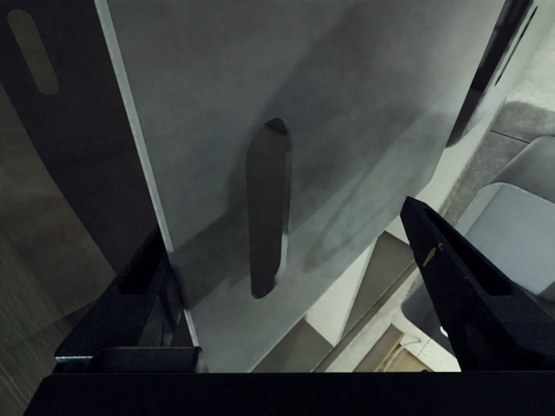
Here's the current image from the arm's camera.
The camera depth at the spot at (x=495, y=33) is 530 mm.
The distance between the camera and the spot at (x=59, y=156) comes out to 369 mm.
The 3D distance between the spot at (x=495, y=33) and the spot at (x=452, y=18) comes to 517 mm.
